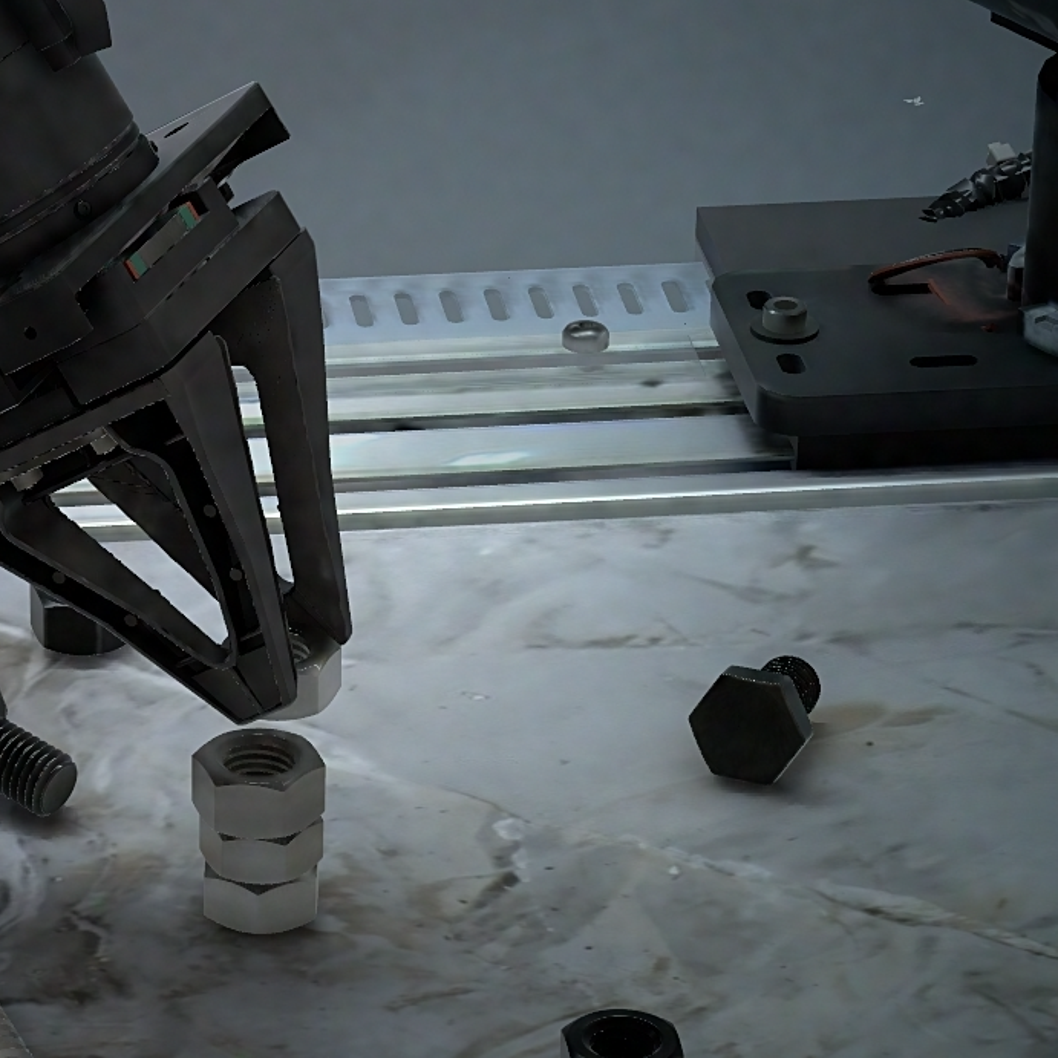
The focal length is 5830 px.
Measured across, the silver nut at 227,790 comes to 2.6 cm.
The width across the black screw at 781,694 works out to 2.2 cm.
